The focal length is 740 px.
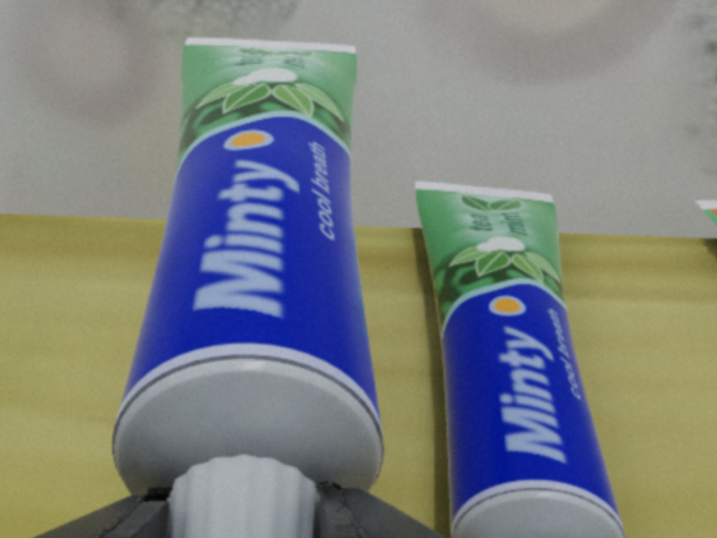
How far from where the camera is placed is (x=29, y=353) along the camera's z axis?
0.208 m

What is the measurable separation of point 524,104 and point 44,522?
0.250m

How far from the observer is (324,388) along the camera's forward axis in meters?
0.082

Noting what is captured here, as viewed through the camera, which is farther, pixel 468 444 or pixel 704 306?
pixel 704 306

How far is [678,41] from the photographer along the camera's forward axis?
0.993 ft

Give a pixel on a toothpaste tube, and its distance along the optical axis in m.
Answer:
(489, 243), 0.223 m

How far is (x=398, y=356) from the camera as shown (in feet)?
0.712

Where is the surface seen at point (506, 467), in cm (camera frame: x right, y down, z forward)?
(2.8, 3.8, 14.7)

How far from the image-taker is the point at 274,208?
10.6 cm

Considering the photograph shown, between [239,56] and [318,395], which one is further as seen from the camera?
[239,56]

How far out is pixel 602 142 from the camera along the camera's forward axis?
329mm

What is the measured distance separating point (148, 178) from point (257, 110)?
24.5cm

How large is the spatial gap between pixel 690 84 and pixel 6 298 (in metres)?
0.272

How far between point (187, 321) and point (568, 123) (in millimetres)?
275

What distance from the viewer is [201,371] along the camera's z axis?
0.079 meters

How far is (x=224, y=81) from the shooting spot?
0.524 feet

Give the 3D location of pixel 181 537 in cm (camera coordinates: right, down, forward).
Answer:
(-1.8, 2.7, 7.4)

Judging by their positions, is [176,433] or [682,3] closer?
[176,433]
